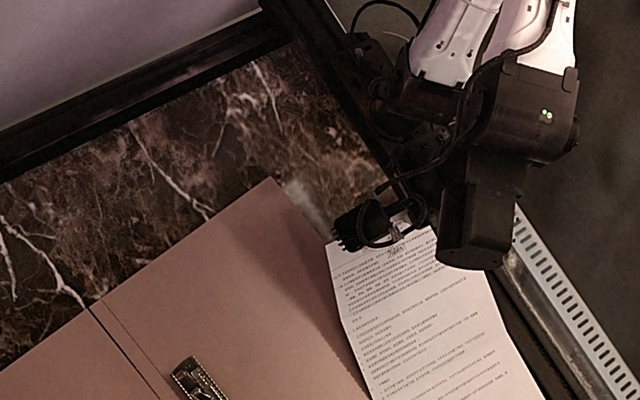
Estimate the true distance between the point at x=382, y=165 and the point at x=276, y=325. 23.6cm
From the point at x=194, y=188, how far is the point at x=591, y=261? 49.3cm
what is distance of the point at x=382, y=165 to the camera 110.5cm
